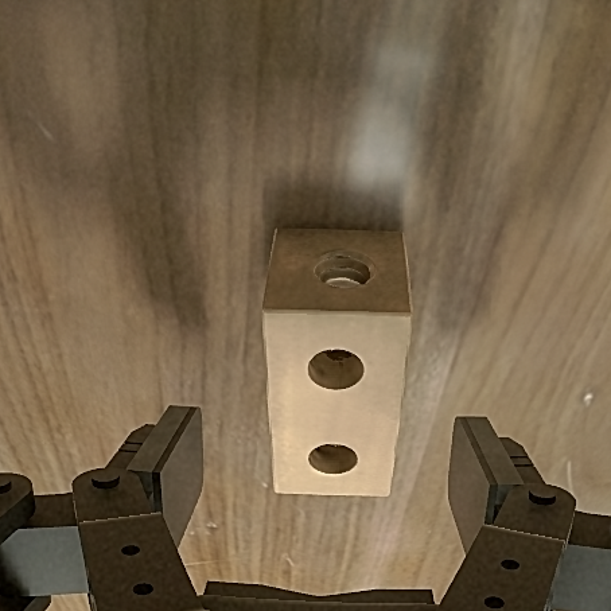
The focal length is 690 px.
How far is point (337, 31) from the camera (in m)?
0.127
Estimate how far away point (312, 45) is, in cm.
12.9
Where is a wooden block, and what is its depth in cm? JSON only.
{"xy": [316, 281], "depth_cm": 13.9}
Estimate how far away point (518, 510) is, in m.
0.106
